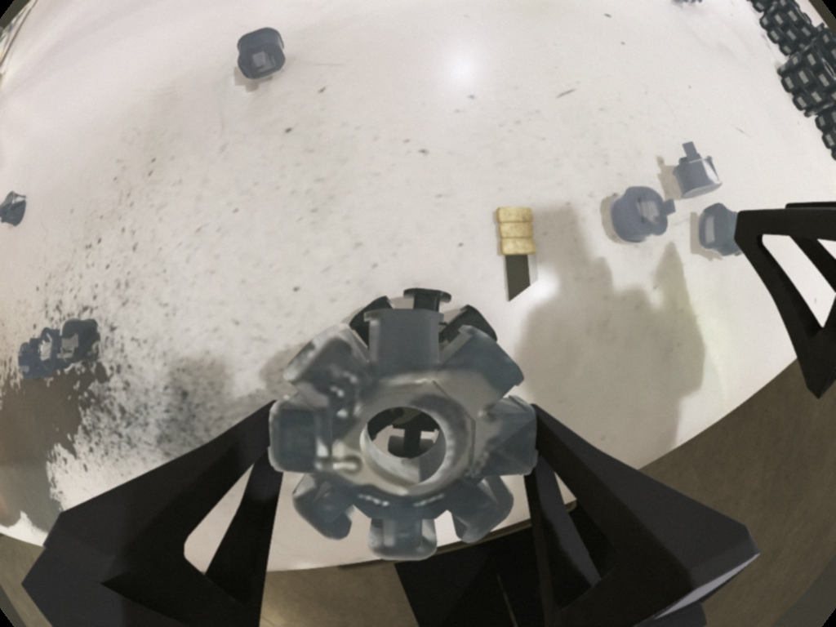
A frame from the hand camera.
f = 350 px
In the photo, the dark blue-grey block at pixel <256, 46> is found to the left of the gripper.
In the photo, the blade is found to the right of the gripper.
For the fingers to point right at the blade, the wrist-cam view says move up.
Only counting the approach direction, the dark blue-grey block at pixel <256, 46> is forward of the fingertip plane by 141 millimetres.
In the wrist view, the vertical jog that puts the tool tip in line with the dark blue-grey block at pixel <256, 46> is 150 millimetres up.
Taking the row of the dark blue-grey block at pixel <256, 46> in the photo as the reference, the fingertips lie below it.
